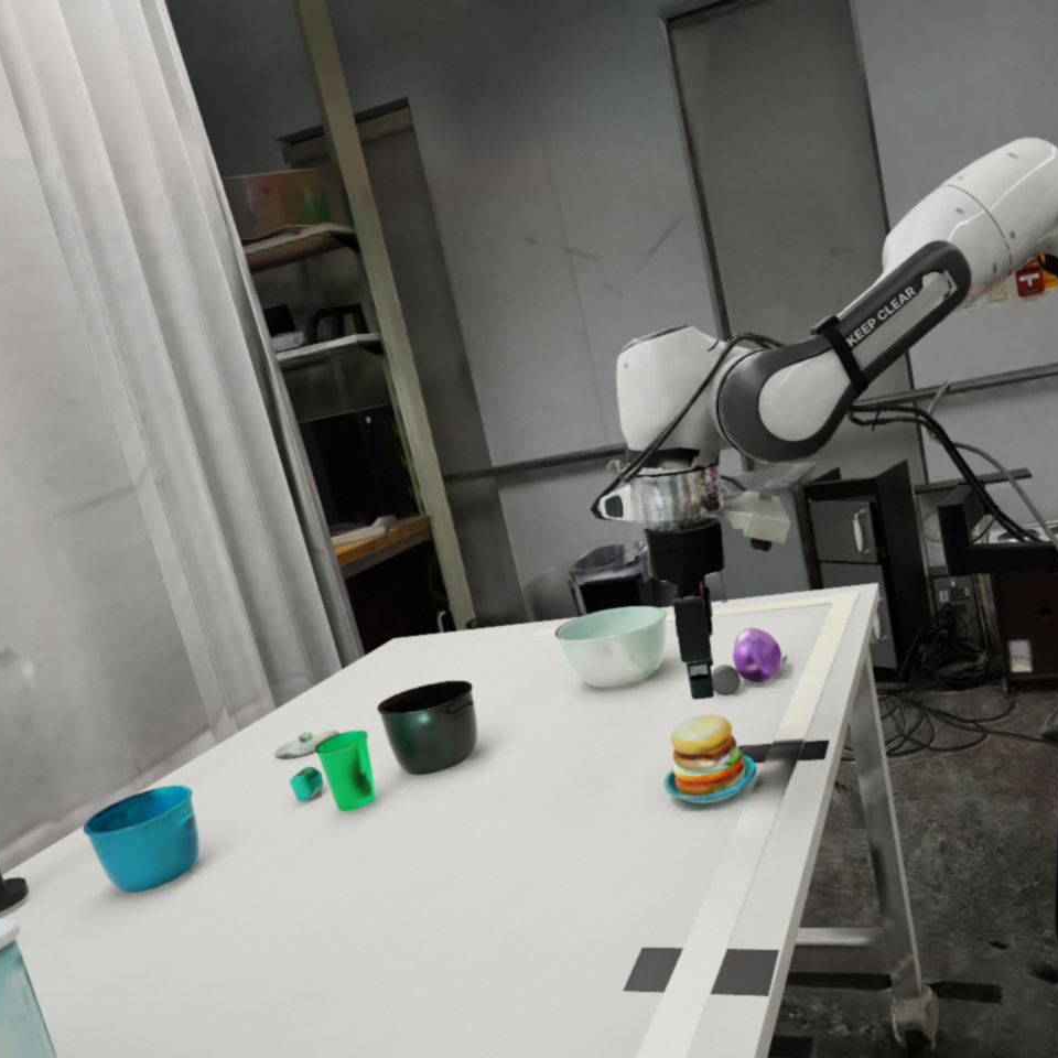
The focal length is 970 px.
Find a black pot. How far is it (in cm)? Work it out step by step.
Position in the image: (409, 720)
Endpoints: (389, 742), (475, 713)
Size in pixels = sqrt((475 - 389)^2 + (742 - 713)^2) = 91 px
Physical size ≈ 10.9 cm
Distance from the camera = focal length * physical size / size in pixels = 970 * 10.9 / 91 = 116.2 cm
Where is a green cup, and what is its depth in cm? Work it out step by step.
Position in the image: (356, 774)
Endpoints: (337, 734), (365, 804)
Size in pixels = sqrt((365 - 337)^2 + (804 - 734)^2) = 75 px
Physical size ≈ 9.1 cm
Distance from the camera = focal length * physical size / size in pixels = 970 * 9.1 / 75 = 117.7 cm
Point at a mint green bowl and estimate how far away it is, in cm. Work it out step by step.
Position in the image: (613, 643)
Endpoints: (566, 656), (665, 637)
Size in pixels = sqrt((665 - 566)^2 + (656 - 637)^2) = 101 px
Physical size ≈ 14.2 cm
Distance from the camera = focal length * physical size / size in pixels = 970 * 14.2 / 101 = 136.4 cm
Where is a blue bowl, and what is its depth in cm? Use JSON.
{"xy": [130, 840], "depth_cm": 100.3}
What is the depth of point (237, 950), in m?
0.864
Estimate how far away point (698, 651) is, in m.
0.890
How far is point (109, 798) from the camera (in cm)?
144.3
